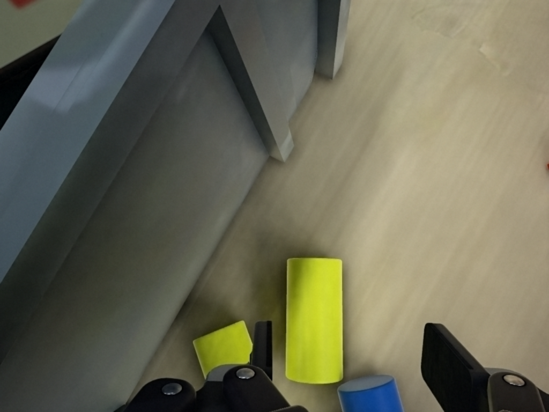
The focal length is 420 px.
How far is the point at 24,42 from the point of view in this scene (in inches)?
6.47

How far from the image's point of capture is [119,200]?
125 mm

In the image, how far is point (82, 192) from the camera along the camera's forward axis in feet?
0.302

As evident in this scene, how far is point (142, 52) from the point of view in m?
0.087

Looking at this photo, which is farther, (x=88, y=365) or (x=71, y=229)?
(x=88, y=365)

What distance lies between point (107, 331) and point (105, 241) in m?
0.056

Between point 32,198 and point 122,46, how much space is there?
0.036 m

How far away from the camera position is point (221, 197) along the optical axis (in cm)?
21.2

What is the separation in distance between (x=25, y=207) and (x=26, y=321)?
0.029 metres

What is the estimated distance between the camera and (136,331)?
0.652ft

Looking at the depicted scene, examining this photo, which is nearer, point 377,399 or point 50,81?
point 50,81

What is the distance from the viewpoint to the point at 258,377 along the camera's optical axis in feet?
0.361

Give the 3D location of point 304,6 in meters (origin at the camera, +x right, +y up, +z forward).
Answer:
(0.013, 0.085, 0.179)

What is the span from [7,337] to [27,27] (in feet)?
0.412

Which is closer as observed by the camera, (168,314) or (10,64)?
(10,64)

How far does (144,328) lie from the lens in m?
0.207

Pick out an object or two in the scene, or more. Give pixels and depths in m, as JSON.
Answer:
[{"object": "long yellow block", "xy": [303, 304], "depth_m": 0.211}]

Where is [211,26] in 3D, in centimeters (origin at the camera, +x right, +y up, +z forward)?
(-1.8, 5.0, 11.8)
